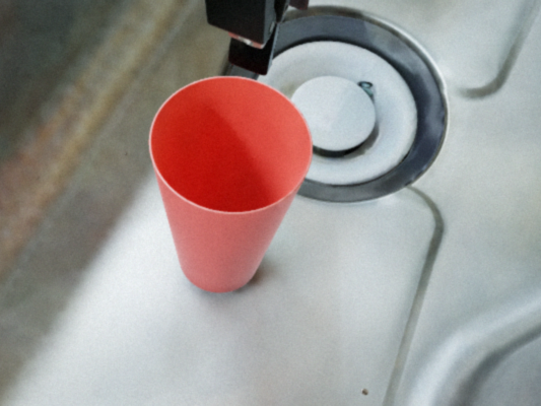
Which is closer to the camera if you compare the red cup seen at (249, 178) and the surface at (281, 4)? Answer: surface at (281, 4)
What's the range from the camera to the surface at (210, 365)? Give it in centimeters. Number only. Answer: 50
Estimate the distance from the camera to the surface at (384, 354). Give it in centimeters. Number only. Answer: 51
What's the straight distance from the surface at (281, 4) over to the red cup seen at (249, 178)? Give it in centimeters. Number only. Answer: 19
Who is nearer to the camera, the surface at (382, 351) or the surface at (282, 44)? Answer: surface at (382, 351)
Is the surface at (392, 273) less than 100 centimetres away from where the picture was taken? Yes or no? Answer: yes
